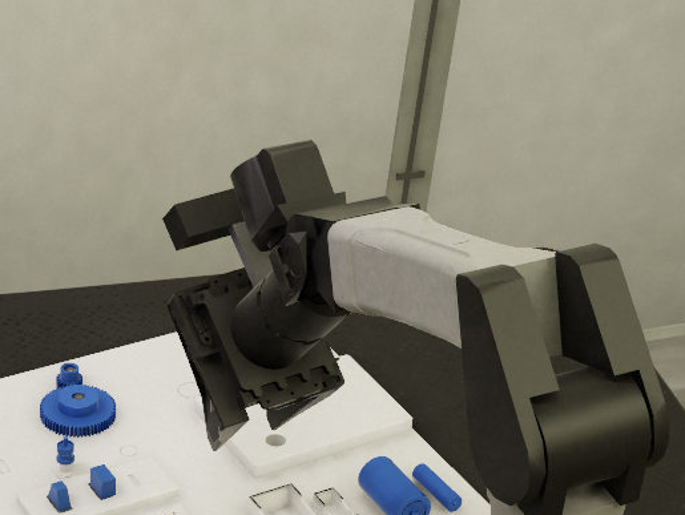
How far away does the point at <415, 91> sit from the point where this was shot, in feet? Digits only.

9.2

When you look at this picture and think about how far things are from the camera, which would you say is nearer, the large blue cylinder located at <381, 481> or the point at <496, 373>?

point at <496, 373>

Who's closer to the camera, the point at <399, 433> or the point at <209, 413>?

point at <209, 413>

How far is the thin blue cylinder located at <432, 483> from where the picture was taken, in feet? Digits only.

5.6

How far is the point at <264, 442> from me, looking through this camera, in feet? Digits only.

5.7

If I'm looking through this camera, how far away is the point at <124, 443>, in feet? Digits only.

5.7

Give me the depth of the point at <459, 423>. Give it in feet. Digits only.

5.9

